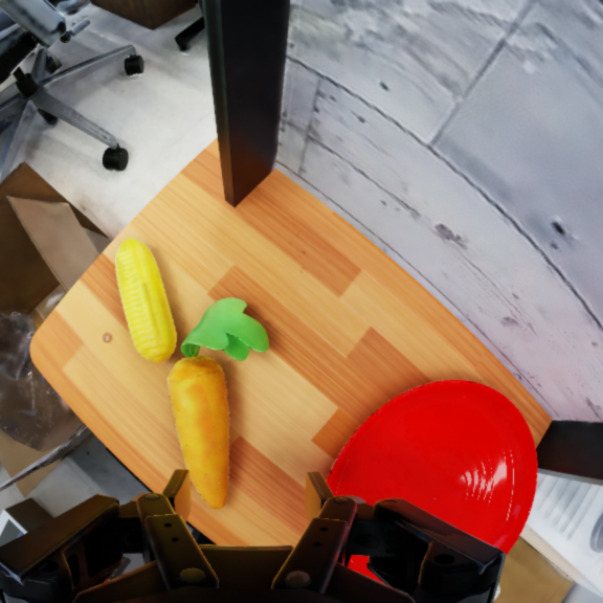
<question>How wide is the yellow corn near (149, 325) from the gripper's point of view? Measure in centimeters.</question>
<answer>3.2</answer>
<question>the depth at the toy vegetable near (203, 393)? Measure in centimeters.</question>
<answer>21.6</answer>
<question>How far is the yellow corn near (149, 325) to the toy vegetable near (203, 393)? Measure in centimeters.</question>
<answer>5.6</answer>
